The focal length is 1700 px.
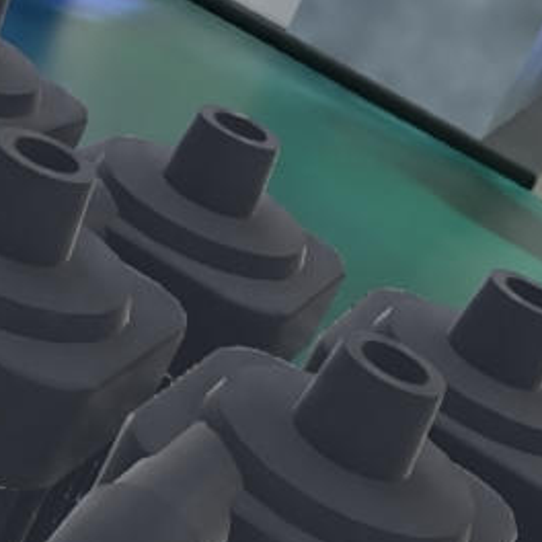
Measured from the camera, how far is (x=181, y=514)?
0.512ft

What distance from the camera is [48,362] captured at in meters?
0.174

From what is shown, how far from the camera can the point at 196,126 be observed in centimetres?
22.4

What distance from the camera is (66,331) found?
0.179 metres

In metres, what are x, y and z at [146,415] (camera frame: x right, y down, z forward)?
(-0.013, 0.015, 0.174)

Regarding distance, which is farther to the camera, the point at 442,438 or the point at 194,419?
the point at 442,438

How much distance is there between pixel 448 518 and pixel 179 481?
0.102 feet

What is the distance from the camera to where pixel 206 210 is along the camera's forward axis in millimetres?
223

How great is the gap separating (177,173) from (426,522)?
0.070 meters

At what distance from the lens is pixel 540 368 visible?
21.7 cm

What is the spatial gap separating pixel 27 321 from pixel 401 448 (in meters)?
0.041

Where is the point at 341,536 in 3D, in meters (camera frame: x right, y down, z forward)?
(0.007, 0.026, 0.167)

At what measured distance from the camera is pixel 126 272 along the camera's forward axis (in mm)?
195

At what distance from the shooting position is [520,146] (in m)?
0.571

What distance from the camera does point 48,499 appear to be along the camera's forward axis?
196mm

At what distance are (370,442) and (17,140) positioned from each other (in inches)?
2.01

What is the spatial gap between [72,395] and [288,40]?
0.402 m

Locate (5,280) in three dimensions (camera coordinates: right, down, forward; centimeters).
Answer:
(-2.8, 0.1, 17.8)
